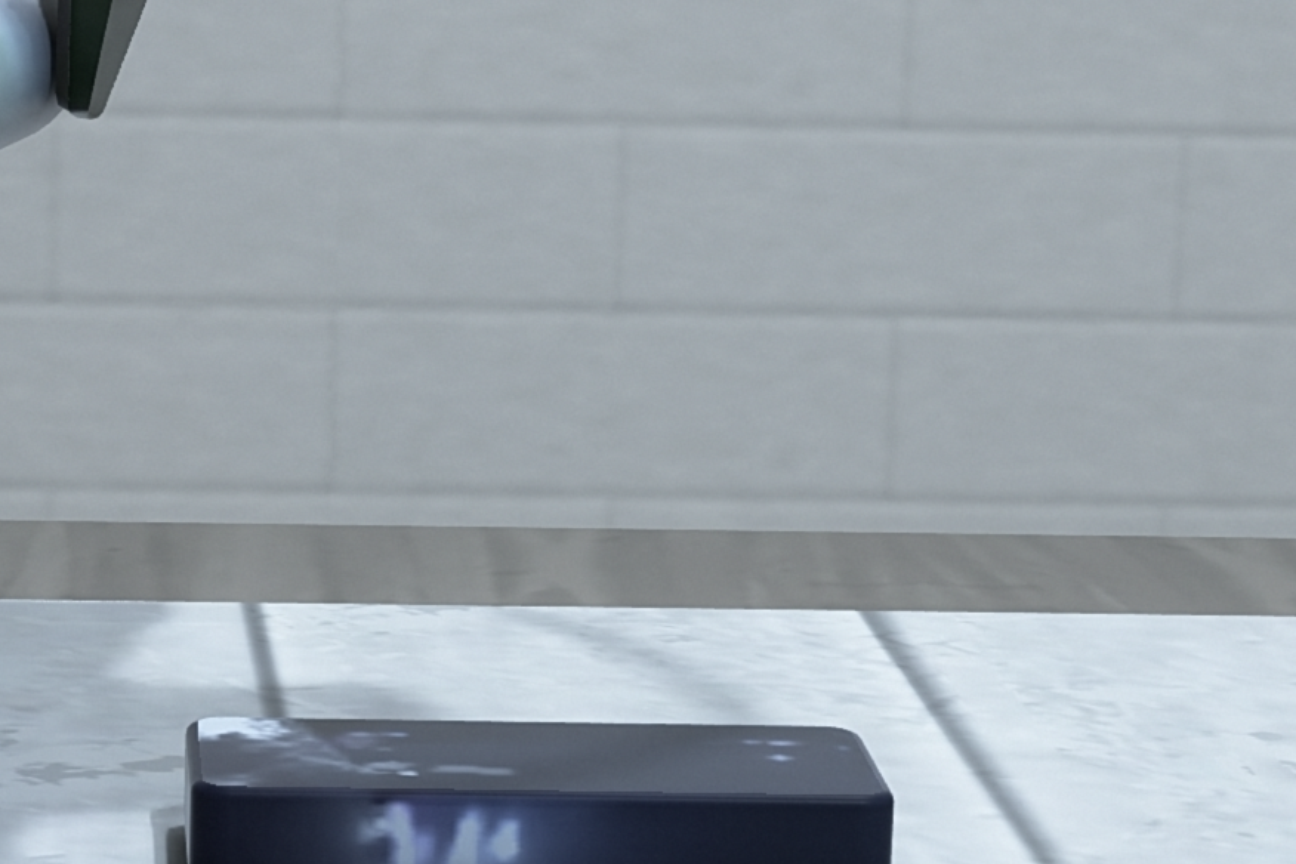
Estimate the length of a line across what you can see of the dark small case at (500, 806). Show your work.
Actual size ≈ 8.7 cm
Edges: (183, 802), (893, 812)
Size in the image = √((893 − 183)² + (812 − 802)²) = 710 px
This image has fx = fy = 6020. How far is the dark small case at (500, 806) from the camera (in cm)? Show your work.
Distance = focal length × actual size / size in the image = 6020 × 8.7 / 710 = 73.8 cm
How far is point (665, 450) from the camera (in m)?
2.505
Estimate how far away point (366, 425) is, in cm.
249.5
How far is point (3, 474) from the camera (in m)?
2.491
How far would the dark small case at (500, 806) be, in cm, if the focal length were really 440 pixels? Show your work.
Distance = focal length × actual size / size in the image = 440 × 8.7 / 710 = 5.4 cm
